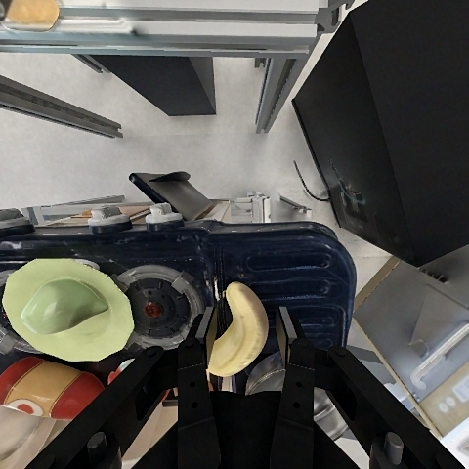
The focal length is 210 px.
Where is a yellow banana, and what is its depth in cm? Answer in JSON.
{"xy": [249, 341], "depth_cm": 15.6}
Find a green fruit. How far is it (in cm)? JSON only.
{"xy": [75, 305], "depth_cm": 14.3}
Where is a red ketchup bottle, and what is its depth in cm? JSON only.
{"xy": [46, 385], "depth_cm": 17.6}
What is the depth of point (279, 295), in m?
0.18
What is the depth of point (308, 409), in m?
0.08
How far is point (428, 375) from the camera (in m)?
0.48
